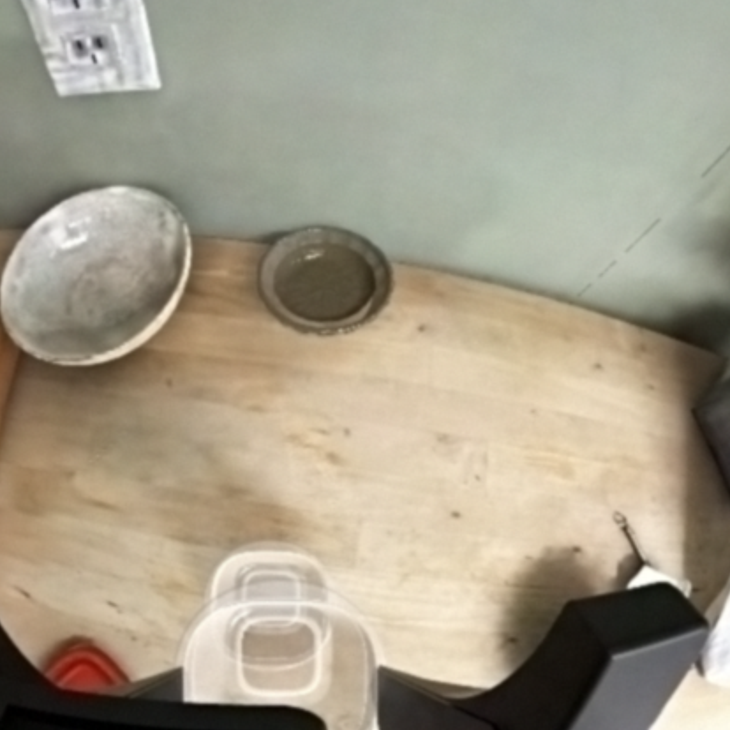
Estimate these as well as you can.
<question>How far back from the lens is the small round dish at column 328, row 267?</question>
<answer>369 millimeters</answer>
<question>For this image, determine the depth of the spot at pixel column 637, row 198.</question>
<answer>295 millimeters</answer>
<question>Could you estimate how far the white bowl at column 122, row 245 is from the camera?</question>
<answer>342 millimeters</answer>
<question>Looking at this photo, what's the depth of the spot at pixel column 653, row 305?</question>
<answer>410 millimeters</answer>
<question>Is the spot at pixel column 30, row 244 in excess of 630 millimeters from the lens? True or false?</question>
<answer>false</answer>
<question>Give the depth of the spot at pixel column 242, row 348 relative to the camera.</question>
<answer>340 millimeters</answer>
